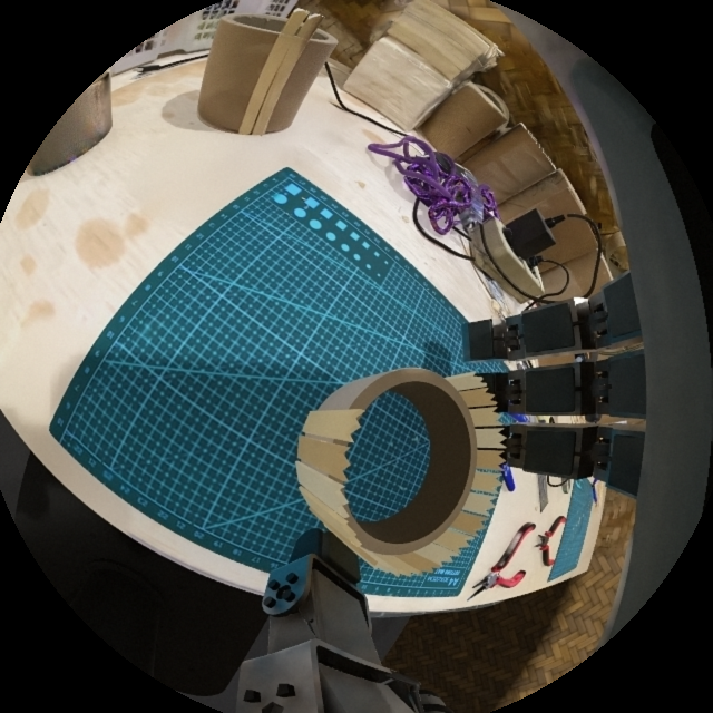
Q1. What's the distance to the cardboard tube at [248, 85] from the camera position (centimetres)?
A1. 9.9cm.

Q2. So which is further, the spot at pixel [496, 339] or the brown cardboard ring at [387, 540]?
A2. The spot at pixel [496, 339].

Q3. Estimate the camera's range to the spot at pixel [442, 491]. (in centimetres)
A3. 13.3cm.

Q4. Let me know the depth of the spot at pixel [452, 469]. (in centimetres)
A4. 13.7cm.

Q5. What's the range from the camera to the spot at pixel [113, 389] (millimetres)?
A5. 81mm.

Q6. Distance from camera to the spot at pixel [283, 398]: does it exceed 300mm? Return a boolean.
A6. False

